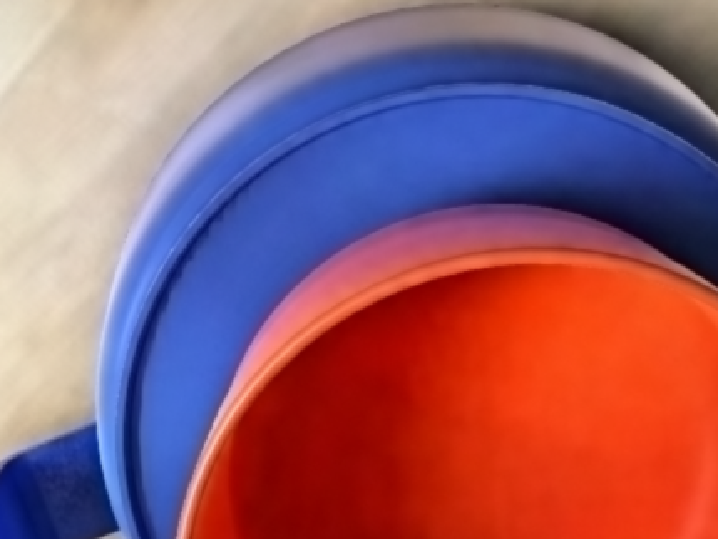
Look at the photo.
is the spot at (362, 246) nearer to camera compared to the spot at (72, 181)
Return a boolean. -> True
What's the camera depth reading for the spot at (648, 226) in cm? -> 22.0 cm.
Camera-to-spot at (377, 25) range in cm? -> 24.7 cm.
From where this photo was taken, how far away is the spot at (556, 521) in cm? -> 22.3 cm.
